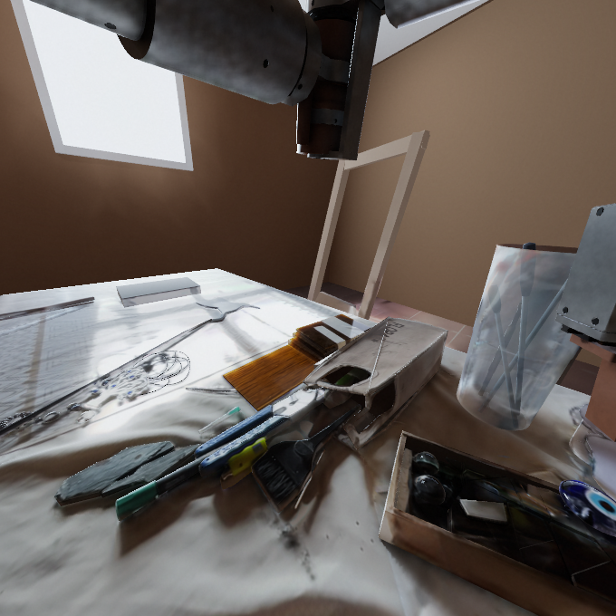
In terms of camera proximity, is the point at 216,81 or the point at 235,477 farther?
the point at 235,477

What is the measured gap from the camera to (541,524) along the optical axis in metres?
0.205

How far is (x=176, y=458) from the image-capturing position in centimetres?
26.1

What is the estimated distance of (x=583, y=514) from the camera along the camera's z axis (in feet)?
0.666

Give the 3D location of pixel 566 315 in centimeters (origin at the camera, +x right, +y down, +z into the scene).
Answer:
(18.9, 0.7, 18.2)

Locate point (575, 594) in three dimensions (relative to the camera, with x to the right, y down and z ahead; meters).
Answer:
(0.179, 0.195, 0.162)

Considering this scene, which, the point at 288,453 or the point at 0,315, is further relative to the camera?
the point at 0,315

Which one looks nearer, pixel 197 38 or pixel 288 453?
pixel 197 38

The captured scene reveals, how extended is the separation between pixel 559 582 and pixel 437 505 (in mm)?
76

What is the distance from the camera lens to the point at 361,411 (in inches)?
10.62

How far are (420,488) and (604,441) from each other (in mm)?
274

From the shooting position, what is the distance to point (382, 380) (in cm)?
29.3

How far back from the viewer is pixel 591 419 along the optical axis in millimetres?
191

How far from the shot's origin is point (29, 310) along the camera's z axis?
0.574 m

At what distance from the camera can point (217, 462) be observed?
24.3 cm

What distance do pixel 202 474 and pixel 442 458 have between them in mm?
262
